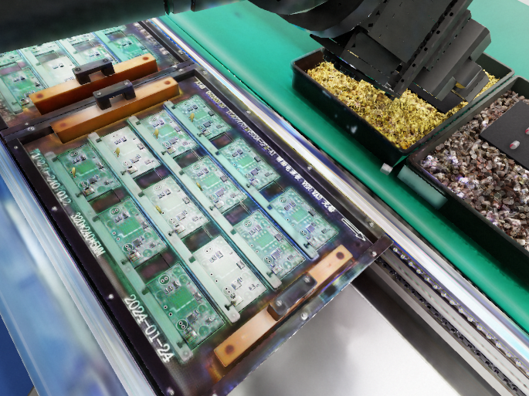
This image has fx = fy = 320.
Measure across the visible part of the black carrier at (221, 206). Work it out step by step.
Real size ≈ 22.8 cm
Edges: (92, 286), (302, 157)
Apparent size = √((302 - 92)² + (286 - 157)²) = 246 px
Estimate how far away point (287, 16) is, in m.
0.200
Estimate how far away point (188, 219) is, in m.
0.306
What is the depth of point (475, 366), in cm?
32.0
